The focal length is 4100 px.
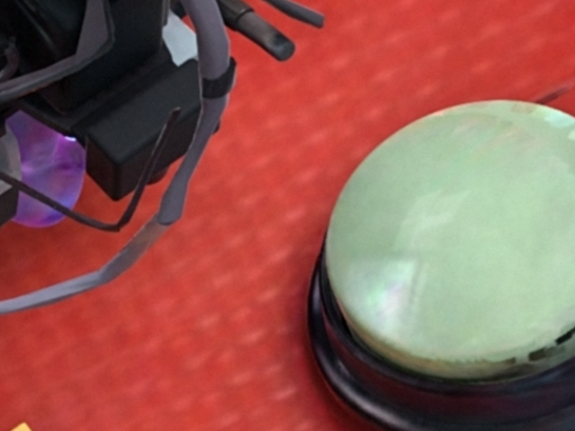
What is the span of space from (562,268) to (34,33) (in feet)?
0.473

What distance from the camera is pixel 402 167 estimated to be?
3.111 feet

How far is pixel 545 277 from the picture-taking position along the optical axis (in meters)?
0.923

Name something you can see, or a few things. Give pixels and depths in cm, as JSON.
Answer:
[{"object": "green button", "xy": [459, 357], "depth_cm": 92.2}]

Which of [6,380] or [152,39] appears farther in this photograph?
[6,380]

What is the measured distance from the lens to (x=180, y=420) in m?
0.958

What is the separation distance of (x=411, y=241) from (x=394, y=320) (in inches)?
0.75

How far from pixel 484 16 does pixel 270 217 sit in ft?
0.263

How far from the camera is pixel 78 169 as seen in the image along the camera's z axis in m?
0.941

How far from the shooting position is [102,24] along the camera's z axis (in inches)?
32.91

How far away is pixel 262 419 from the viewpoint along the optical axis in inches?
37.78

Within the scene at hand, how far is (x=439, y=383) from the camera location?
92.8cm

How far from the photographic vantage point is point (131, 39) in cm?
86.1

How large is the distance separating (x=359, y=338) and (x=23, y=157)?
0.289ft

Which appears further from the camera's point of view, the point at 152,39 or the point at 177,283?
the point at 177,283

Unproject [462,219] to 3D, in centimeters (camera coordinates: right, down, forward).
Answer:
(4.0, 0.1, 93.2)

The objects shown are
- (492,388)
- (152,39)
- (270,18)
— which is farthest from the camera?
(270,18)

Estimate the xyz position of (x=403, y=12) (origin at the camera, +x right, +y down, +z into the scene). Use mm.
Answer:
(29, -51, 1019)
